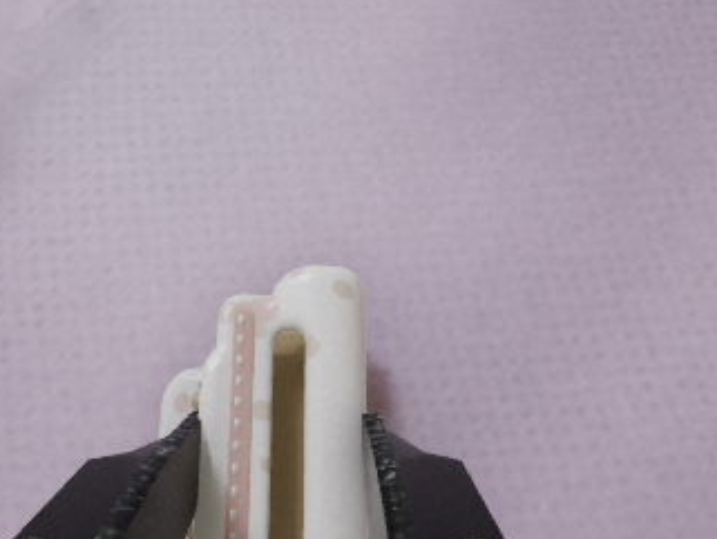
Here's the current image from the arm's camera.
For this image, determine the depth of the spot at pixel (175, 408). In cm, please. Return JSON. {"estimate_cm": 13.3}
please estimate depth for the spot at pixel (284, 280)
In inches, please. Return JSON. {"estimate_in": 4.8}
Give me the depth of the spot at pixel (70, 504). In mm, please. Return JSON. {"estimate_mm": 76}
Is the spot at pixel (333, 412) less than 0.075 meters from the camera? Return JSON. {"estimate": false}
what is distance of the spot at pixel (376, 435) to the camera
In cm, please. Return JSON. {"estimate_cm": 10.1}
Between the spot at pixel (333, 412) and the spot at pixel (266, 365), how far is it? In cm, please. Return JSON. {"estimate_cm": 1.7}
